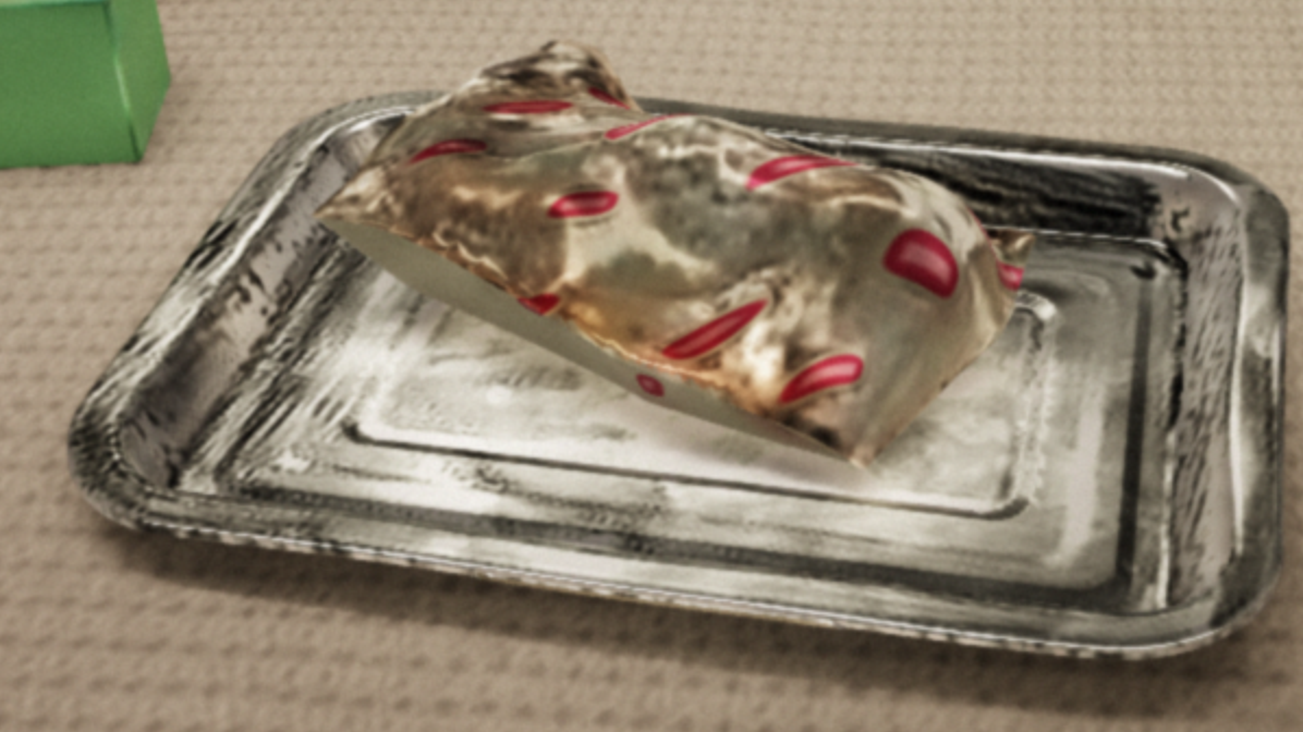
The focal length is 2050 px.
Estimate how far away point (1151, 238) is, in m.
0.518
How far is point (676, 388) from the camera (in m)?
0.446
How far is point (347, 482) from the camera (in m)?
0.453
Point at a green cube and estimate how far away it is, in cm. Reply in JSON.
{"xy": [64, 44], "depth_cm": 55.6}
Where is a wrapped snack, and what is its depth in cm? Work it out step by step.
Position in the image: (765, 321)
Edges: (387, 130), (970, 363)
Span in pixels = sqrt((970 - 387)^2 + (363 - 130)^2) = 628 px
True span ≈ 15.0 cm
Depth = focal length * true span / span in pixels = 2050 * 15.0 / 628 = 49.0 cm
